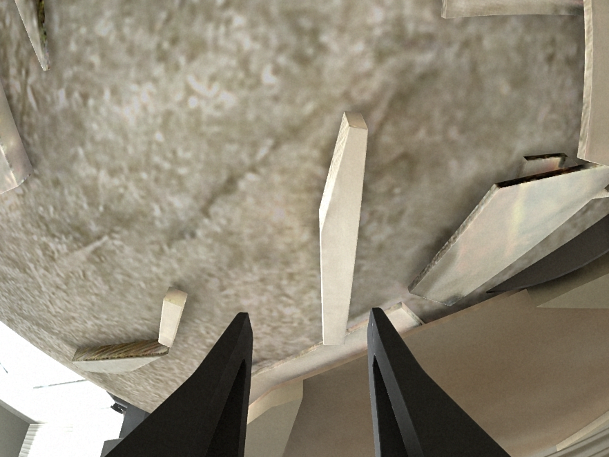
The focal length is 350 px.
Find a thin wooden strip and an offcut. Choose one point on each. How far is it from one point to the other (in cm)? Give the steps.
Thin wooden strip: pixel (342, 249), depth ≈ 13.4 cm
Offcut: pixel (557, 195), depth ≈ 12.5 cm
Difference in the image plane ≈ 9.6 cm
Depth difference = 13.4 - 12.5 = 0.9 cm
Distance = √(difference in the image plane² + depth difference²) = √(9.6² + 0.9²) = 9.6 cm
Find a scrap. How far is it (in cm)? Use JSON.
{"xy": [170, 327], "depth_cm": 17.8}
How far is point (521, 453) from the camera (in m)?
0.445
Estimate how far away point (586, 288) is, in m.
0.145
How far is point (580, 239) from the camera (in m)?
0.148
